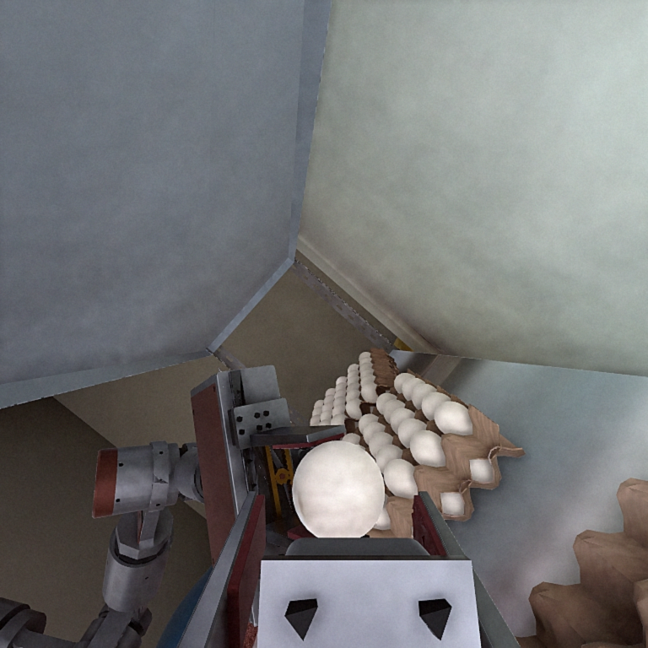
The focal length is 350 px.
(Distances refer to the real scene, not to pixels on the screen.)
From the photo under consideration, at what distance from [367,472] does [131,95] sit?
0.800 feet

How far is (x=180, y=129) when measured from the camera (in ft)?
0.863

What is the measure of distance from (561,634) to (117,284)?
462 millimetres

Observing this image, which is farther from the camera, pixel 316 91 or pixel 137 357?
pixel 137 357

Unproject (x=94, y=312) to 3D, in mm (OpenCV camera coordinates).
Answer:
(-232, -11, 353)

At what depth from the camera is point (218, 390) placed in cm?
23.5

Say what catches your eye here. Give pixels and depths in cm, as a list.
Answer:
- egg trays (461, 503): 39.4 cm

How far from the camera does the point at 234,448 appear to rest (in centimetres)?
22.8

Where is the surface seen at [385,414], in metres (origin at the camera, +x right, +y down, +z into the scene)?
(0.100, 0.148, 0.572)

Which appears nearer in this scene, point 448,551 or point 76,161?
point 448,551

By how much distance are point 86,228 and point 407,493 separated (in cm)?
41.5

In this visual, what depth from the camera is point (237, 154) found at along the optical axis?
36.5 cm

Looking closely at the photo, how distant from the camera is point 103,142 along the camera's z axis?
214 millimetres

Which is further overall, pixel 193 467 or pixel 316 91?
pixel 316 91

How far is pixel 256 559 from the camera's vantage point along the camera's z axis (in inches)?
4.63

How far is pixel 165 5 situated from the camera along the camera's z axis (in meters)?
0.184

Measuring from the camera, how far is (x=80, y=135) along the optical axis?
198 millimetres

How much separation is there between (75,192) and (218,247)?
0.297 m
